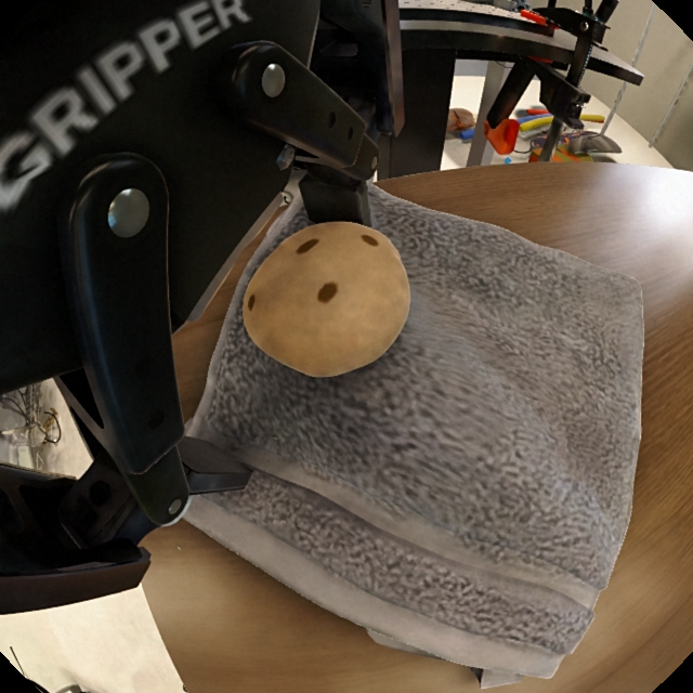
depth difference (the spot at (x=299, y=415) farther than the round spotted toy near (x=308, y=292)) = 0.02 m
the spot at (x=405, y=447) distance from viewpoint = 0.08 m
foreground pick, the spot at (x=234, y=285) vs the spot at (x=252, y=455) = The spot at (x=252, y=455)
